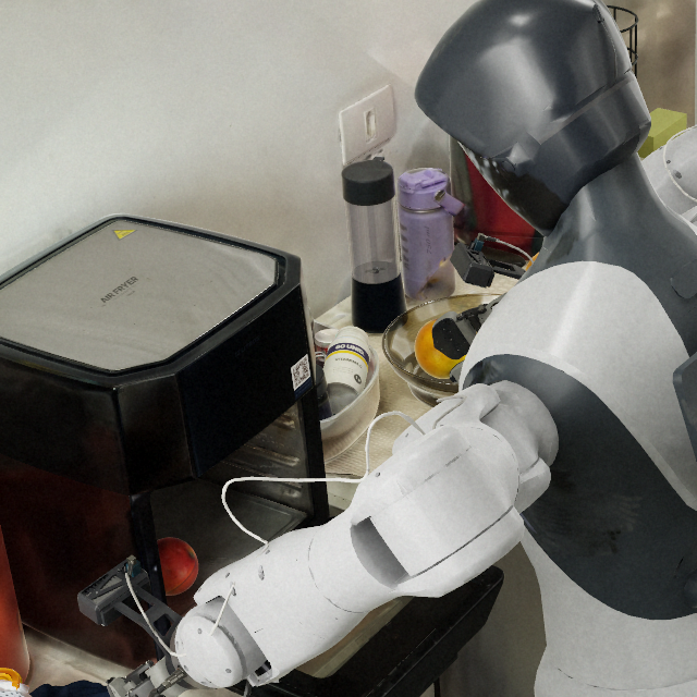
Question: How far off is point [39, 7] from whoever took this picture? Roughly is fine.
Answer: Around 7 feet.

Question: between the clear blender bottle at pixel [376, 305] and point [595, 403] which is further from camera
Answer: The clear blender bottle at pixel [376, 305] is more distant.

Question: Tell me how far into the scene point [658, 81] sits, measured from the camera. Roughly is fine.
Answer: The camera is 12 feet from point [658, 81].

Question: What's the range from the camera to point [316, 51]? Roughly is fine.
Answer: Somewhere near 9 feet.

Question: camera distance: point [505, 20] less than point [120, 635]? Reply YES or NO.
Answer: YES

Question: Give an estimate of the distance between the clear blender bottle at pixel [376, 305] and point [39, 7]. Roughly is fine.
Answer: I get 2 feet.

Question: How far into the scene is point [680, 695], counting from the camera? Roughly is fine.
Answer: I'd say 7 feet.

Question: how far is it point [120, 635] to point [505, 20]
Roughly is fine.
Answer: ~3 feet

